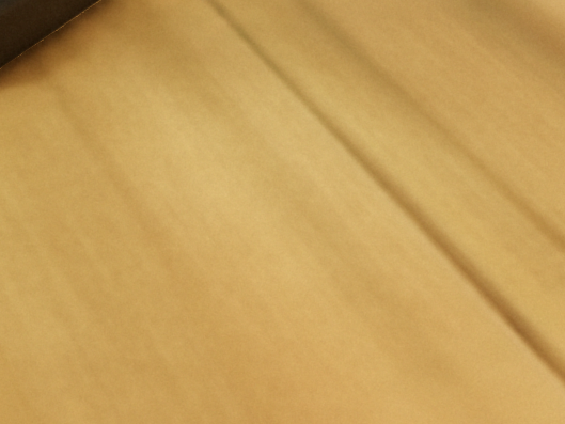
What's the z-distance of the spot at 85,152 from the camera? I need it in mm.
295 mm.
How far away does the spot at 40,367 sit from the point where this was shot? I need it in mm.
241 mm.
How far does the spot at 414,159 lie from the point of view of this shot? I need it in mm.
301 mm.
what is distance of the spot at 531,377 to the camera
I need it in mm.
249 mm.
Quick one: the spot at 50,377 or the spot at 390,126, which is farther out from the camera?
The spot at 390,126.
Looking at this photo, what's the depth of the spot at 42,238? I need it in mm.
270 mm.
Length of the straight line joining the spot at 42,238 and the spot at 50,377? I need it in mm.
45 mm.
